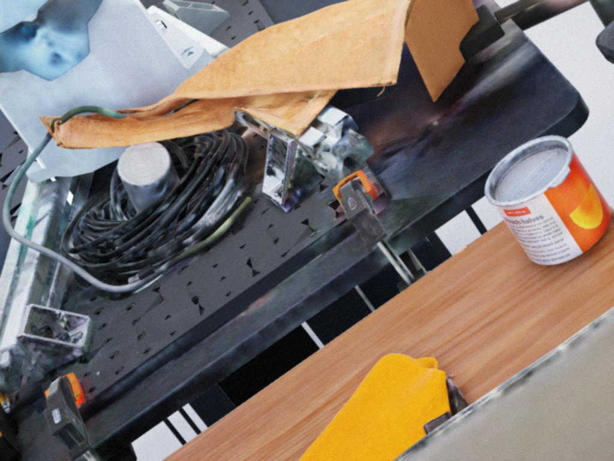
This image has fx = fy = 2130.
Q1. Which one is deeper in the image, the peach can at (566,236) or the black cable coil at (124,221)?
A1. the black cable coil

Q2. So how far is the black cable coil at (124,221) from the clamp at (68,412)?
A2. ~0.22 metres

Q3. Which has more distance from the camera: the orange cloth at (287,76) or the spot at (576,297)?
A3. the orange cloth at (287,76)

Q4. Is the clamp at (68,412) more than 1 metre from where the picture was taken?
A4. yep

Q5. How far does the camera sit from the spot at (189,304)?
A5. ~1.62 metres

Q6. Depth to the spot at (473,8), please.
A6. ~1.68 metres

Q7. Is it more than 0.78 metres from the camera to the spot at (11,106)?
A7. yep

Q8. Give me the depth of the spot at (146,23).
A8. ~1.77 metres

